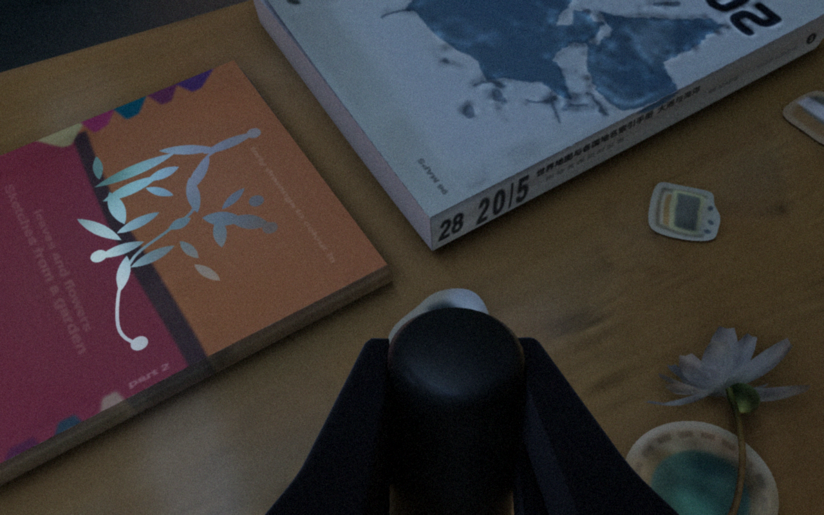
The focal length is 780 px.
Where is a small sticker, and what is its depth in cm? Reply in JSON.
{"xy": [673, 206], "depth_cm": 40.5}
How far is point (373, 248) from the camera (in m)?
0.373
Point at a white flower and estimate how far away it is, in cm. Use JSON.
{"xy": [734, 367], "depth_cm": 33.6}
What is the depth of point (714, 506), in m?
0.321
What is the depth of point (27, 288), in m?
0.361
